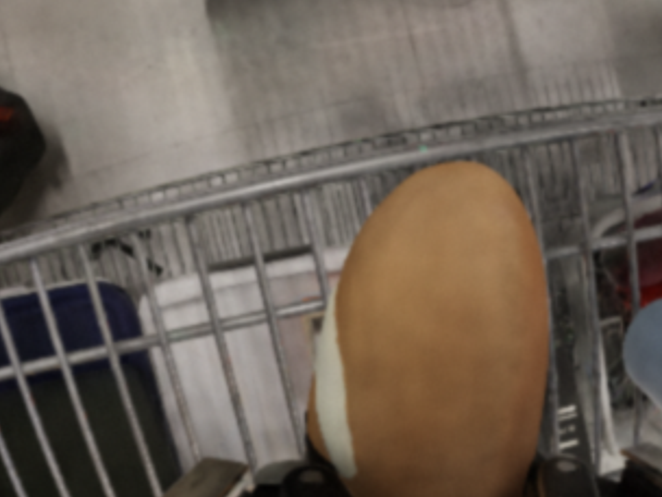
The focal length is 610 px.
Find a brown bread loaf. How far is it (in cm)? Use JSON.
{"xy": [419, 391], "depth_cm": 11.7}
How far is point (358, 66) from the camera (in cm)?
86.0
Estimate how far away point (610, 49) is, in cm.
83.2
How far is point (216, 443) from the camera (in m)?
0.69
